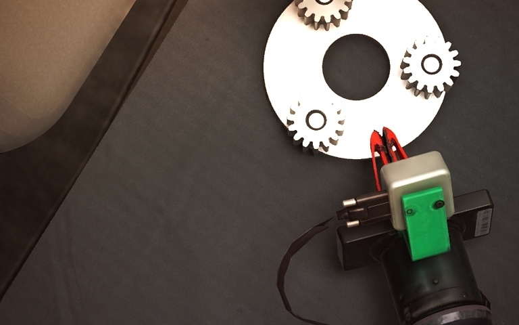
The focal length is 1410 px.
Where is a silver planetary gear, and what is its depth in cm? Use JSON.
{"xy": [317, 11], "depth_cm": 102.4}
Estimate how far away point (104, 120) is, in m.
1.642
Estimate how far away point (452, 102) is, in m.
1.047
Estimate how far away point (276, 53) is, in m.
1.047
